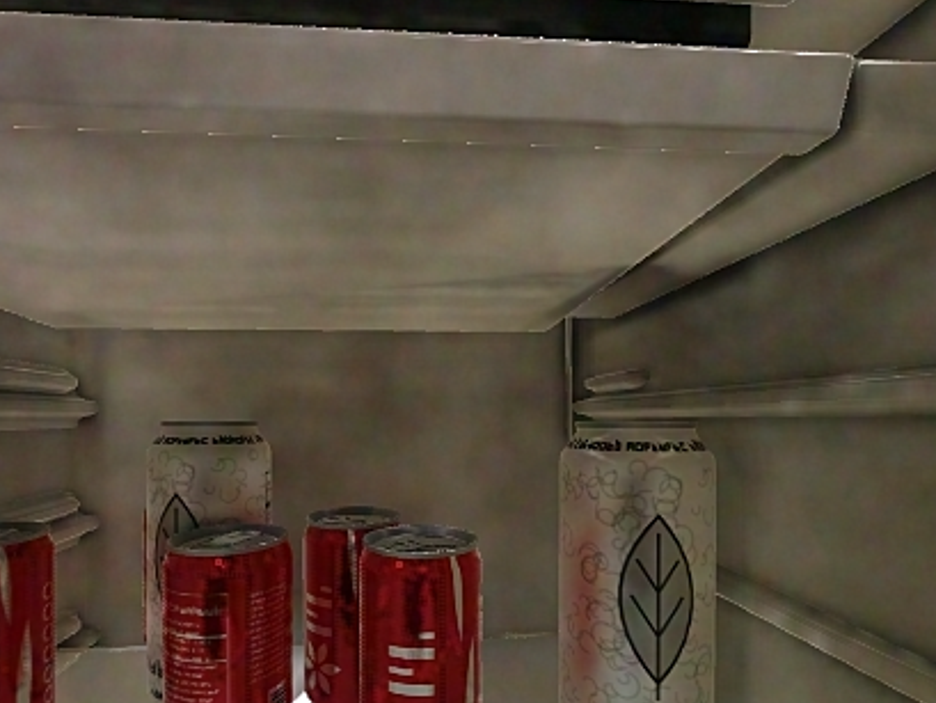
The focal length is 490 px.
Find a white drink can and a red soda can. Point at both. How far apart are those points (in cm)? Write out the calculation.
White drink can: pixel (609, 685), depth: about 20.1 cm
Red soda can: pixel (408, 635), depth: about 19.5 cm
Gap in the image plane: about 8.6 cm
Depth gap = 20.1 - 19.5 = 0.6 cm
Straight-line distance = sqrt(gap in the image plane^2 + depth gap^2) = sqrt(8.6^2 + 0.6^2) = 8.6 cm
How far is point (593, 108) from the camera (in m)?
0.12
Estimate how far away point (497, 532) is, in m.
0.40
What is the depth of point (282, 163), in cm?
13.7
